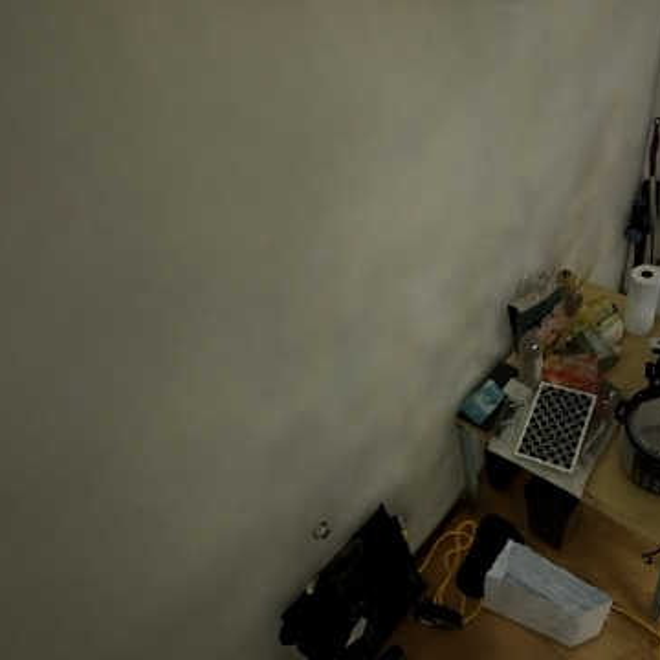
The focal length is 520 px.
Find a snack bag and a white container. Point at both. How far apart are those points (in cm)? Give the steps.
Snack bag: pixel (587, 356), depth: about 196.3 cm
White container: pixel (532, 585), depth: about 216.7 cm
Gap in the image plane: about 98.2 cm
Depth gap = 216.7 - 196.3 = 20.4 cm
Total distance = sqrt(gap in the image plane^2 + depth gap^2) = sqrt(98.2^2 + 20.4^2) = 100.3 cm
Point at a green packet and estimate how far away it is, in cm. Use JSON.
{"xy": [607, 354], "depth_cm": 199.1}
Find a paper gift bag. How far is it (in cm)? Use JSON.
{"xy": [538, 318], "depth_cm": 195.9}
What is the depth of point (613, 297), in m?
2.209
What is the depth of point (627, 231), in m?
2.522
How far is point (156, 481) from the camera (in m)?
1.054
